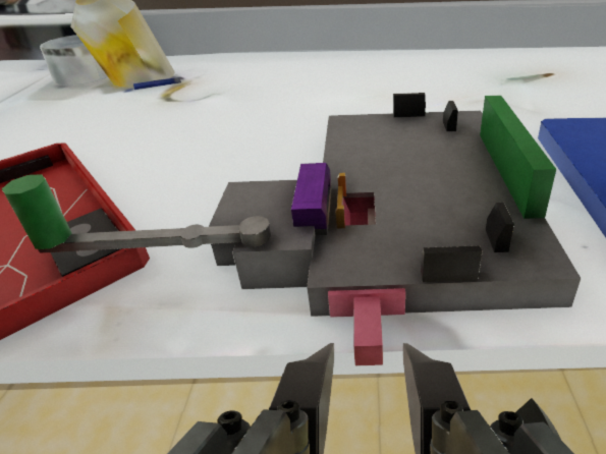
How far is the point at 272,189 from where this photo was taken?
265mm

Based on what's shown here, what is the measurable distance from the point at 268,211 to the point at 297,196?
0.022 meters

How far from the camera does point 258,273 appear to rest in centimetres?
23.4

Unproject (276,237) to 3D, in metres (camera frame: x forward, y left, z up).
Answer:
(0.230, 0.011, -0.003)

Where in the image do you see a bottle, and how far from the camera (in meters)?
(121, 39), 0.468 meters

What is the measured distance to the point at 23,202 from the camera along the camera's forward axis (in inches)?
8.52

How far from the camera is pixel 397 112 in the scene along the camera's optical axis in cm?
33.6

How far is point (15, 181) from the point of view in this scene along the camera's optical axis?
22.3cm

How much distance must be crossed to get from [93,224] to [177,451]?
0.227 meters

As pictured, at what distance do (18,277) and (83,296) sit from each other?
4.5 cm

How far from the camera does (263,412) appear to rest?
10.2 centimetres

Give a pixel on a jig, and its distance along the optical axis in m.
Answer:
(458, 180), 0.261 m

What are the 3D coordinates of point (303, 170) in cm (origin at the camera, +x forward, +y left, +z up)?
(25.6, -0.2, 3.5)

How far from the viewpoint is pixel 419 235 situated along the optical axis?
0.744 ft

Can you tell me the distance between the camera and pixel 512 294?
0.201 meters

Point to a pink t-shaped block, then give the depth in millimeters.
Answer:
[345,304], 210 millimeters
